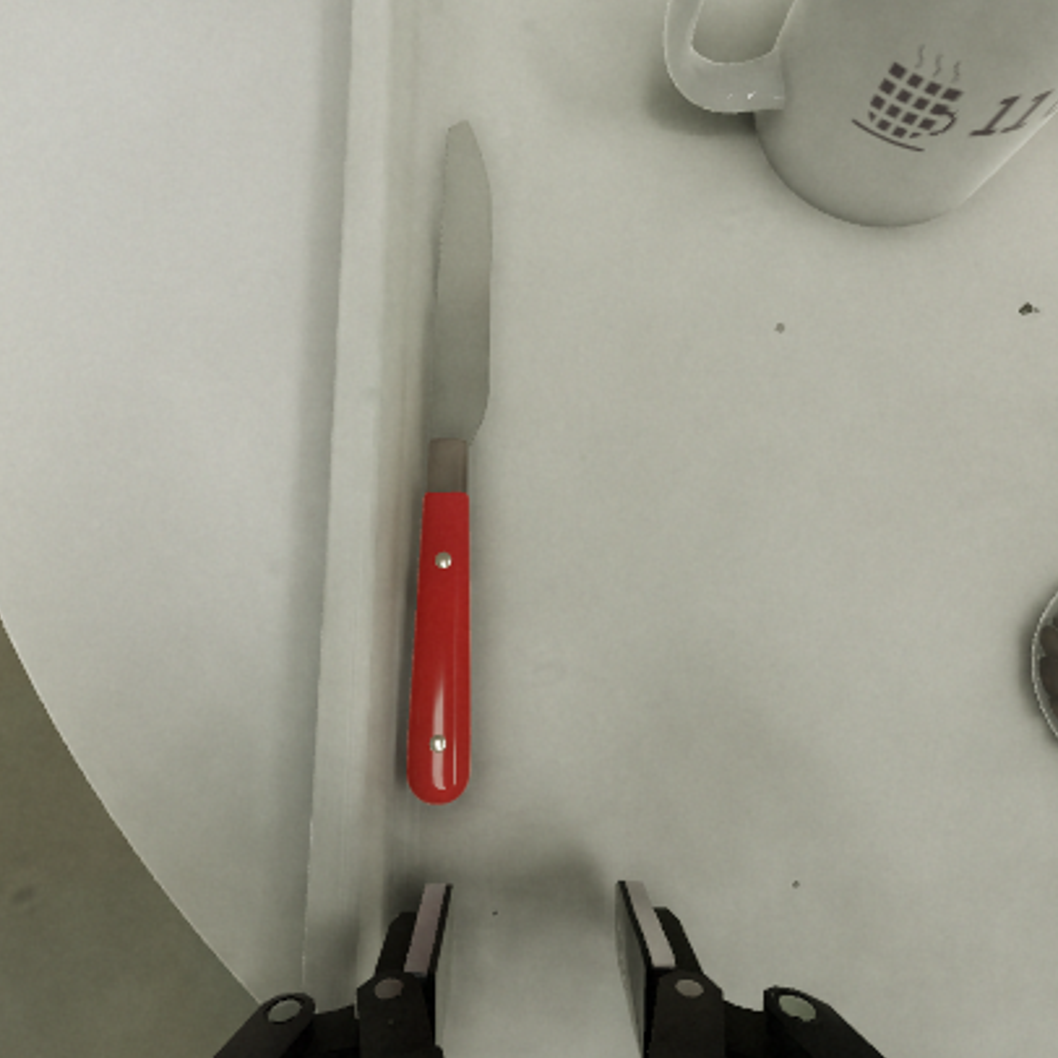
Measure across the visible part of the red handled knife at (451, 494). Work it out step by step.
Real size ≈ 20.8 cm
Endpoints: (436, 804), (469, 125)
Apparent size = √((469 - 436)² + (804 - 125)²) = 680 px
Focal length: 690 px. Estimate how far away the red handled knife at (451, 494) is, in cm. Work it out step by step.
Depth = focal length · real size / apparent size = 690 · 20.8 / 680 = 21.1 cm
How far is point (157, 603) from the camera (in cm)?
20.8
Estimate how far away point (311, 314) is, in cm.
22.4
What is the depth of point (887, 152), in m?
0.192
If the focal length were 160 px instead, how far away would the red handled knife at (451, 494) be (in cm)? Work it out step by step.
Depth = focal length · real size / apparent size = 160 · 20.8 / 680 = 4.9 cm
